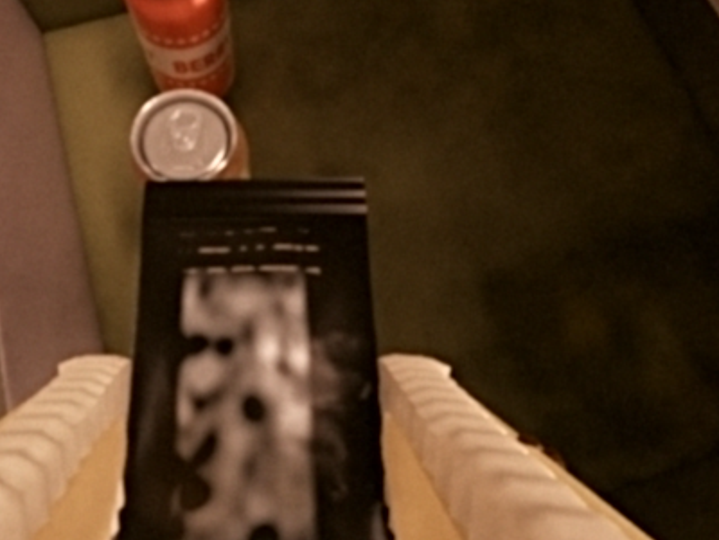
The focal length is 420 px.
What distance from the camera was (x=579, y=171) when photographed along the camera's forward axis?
1.279 ft

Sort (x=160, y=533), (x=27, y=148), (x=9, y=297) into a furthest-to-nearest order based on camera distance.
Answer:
(x=27, y=148), (x=9, y=297), (x=160, y=533)

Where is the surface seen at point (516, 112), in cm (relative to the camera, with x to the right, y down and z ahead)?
(11.9, -13.1, 39.1)

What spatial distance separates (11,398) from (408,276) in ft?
0.863

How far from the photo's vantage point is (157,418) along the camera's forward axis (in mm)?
91

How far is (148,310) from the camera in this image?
0.099m

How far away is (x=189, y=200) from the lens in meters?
0.119

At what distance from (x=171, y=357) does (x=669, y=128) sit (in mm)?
452

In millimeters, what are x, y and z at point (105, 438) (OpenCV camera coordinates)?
(-48, 32, 71)

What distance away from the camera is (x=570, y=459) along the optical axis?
33.5 centimetres

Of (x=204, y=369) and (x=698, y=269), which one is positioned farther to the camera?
(x=698, y=269)

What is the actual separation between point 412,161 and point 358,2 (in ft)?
0.522

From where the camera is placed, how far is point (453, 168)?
0.367 metres

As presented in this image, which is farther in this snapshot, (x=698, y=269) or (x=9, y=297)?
(x=698, y=269)

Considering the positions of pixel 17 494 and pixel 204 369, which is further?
pixel 204 369

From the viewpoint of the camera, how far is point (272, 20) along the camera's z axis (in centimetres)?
36.1

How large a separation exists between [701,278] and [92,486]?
0.436m

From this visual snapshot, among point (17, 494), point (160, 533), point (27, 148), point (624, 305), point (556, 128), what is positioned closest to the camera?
point (17, 494)

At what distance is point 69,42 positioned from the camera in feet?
1.030

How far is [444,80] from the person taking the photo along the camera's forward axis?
1.259ft

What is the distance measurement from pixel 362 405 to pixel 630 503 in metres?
0.283

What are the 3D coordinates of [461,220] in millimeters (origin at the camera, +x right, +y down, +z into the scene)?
(70, -39, 358)

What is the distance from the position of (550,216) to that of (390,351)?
0.167 meters
